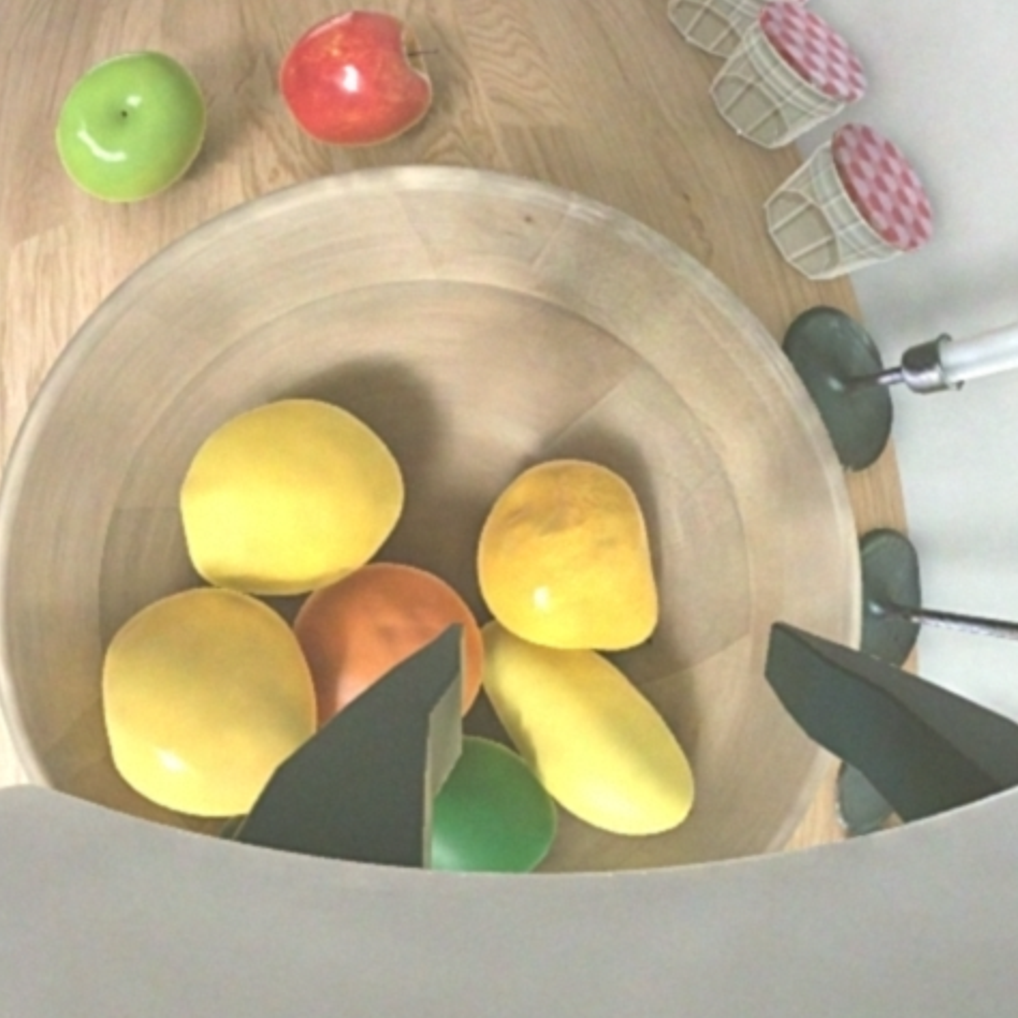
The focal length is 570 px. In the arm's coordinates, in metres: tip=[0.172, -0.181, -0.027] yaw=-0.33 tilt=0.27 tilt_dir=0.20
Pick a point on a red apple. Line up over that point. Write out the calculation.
Red apple: at (346, 84)
Going straight down, the gripper lands at: (557, 626)
Error right in the picture ≈ -0.090 m
Error up in the picture ≈ 0.237 m
Picture right, in the arm's axes = (cos(yaw), sin(yaw)) = (cos(-0.33), sin(-0.33)) = (0.946, -0.324)
Picture up, in the arm's axes = (-sin(yaw), cos(yaw)) = (0.324, 0.946)
Move = error right × picture right + error up × picture up = -0.090 × (0.946, -0.324) + 0.237 × (0.324, 0.946) = (-0.008, 0.253) m
New position = tip + move = (0.172, -0.181) + (-0.008, 0.253) = (0.164, 0.072) m
Length of the move = √((-0.008)² + 0.253²) = 0.253 m
Lined up before the move (within 0.02 m)? 0.253 ≥ 0.02, so no
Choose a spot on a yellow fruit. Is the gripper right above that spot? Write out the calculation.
Yellow fruit: at (576, 537)
Going straight down, the gripper lands at: (557, 626)
Error right in the picture ≈ 0.004 m
Error up in the picture ≈ 0.031 m
Picture right, in the arm's axes = (cos(yaw), sin(yaw)) = (cos(-0.33), sin(-0.33)) = (0.946, -0.324)
Picture up, in the arm's axes = (-sin(yaw), cos(yaw)) = (0.324, 0.946)
Move = error right × picture right + error up × picture up = 0.004 × (0.946, -0.324) + 0.031 × (0.324, 0.946) = (0.014, 0.028) m
New position = tip + move = (0.172, -0.181) + (0.014, 0.028) = (0.186, -0.153) m
Length of the move = √(0.014² + 0.028²) = 0.031 m
Lined up (within 0.02 m)? 0.031 ≥ 0.02, so no
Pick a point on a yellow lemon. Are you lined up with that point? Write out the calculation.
Yellow lemon: at (248, 490)
Going straight down, the gripper lands at: (557, 626)
Error right in the picture ≈ -0.103 m
Error up in the picture ≈ 0.046 m
Picture right, in the arm's axes = (cos(yaw), sin(yaw)) = (cos(-0.33), sin(-0.33)) = (0.946, -0.324)
Picture up, in the arm's axes = (-sin(yaw), cos(yaw)) = (0.324, 0.946)
Move = error right × picture right + error up × picture up = -0.103 × (0.946, -0.324) + 0.046 × (0.324, 0.946) = (-0.083, 0.077) m
New position = tip + move = (0.172, -0.181) + (-0.083, 0.077) = (0.089, -0.104) m
Length of the move = √((-0.083)² + 0.077²) = 0.113 m
Lined up (within 0.02 m)? 0.113 ≥ 0.02, so no
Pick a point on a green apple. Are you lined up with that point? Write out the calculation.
Green apple: at (132, 114)
Going straight down, the gripper lands at: (557, 626)
Error right in the picture ≈ -0.192 m
Error up in the picture ≈ 0.224 m
Picture right, in the arm's axes = (cos(yaw), sin(yaw)) = (cos(-0.33), sin(-0.33)) = (0.946, -0.324)
Picture up, in the arm's axes = (-sin(yaw), cos(yaw)) = (0.324, 0.946)
Move = error right × picture right + error up × picture up = -0.192 × (0.946, -0.324) + 0.224 × (0.324, 0.946) = (-0.109, 0.274) m
New position = tip + move = (0.172, -0.181) + (-0.109, 0.274) = (0.063, 0.093) m
Length of the move = √((-0.109)² + 0.274²) = 0.295 m
Lined up (within 0.02 m)? 0.295 ≥ 0.02, so no
